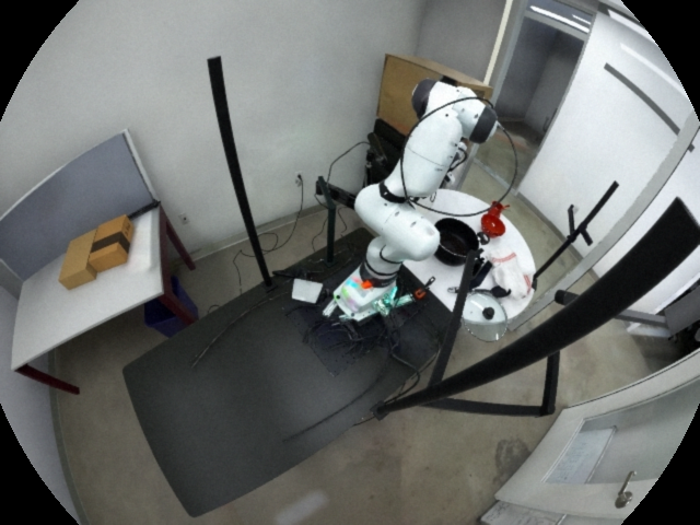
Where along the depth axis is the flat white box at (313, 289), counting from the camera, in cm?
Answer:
91.2 cm
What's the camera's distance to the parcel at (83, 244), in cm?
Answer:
96.1 cm
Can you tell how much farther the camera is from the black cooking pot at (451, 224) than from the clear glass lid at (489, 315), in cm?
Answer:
28.5 cm
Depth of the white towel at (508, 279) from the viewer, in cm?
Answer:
110.5 cm
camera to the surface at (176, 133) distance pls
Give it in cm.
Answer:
115.5 cm
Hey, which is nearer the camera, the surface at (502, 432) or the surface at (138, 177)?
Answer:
The surface at (138, 177)
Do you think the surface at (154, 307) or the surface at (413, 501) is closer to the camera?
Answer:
The surface at (413, 501)
